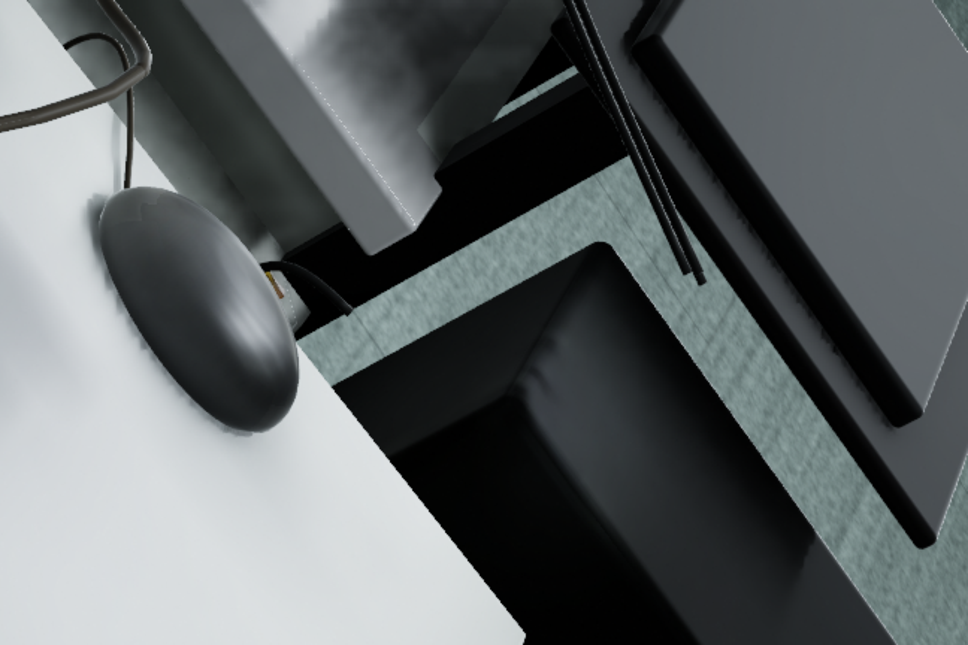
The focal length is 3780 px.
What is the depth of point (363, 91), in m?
1.845
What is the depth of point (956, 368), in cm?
192.0
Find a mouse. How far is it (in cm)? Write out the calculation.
Position in the image: (196, 284)
Edges: (125, 188), (281, 420)
Apparent span = √((281 − 125)² + (420 − 188)²) = 280 px
True span ≈ 10.9 cm
Distance = focal length × true span ÷ apparent span = 3780 × 10.9 ÷ 280 = 147.2 cm
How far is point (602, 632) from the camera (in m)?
1.755
